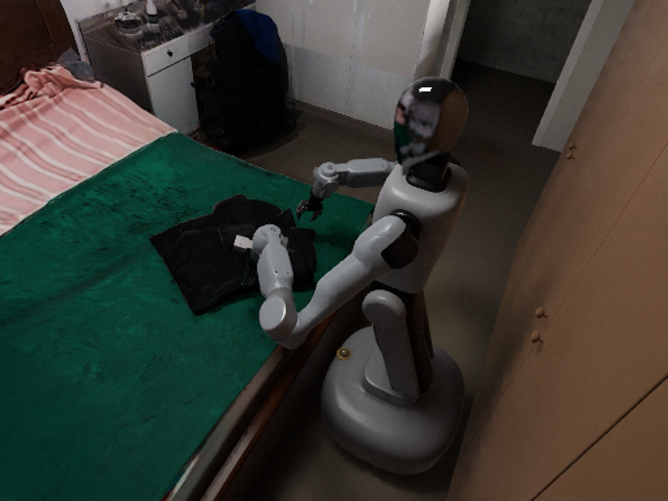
Which sits further from the lens, the pink striped bed sheet located at (x=69, y=154) or pixel (x=405, y=145)?
the pink striped bed sheet located at (x=69, y=154)
Which sits closer to the camera, pixel (x=208, y=407) or pixel (x=365, y=346), in this frame?
pixel (x=208, y=407)
Can you tell how far pixel (x=136, y=435) is from the camera?
1.35 m
What distance separates pixel (x=405, y=145) from the pink striped bed sheet located at (x=69, y=154)?
1.94 m
I'd like the distance from the camera to pixel (x=333, y=349).
2.12 m
Is pixel (x=37, y=149) further away from the camera than pixel (x=175, y=488)? (Y/N)
Y
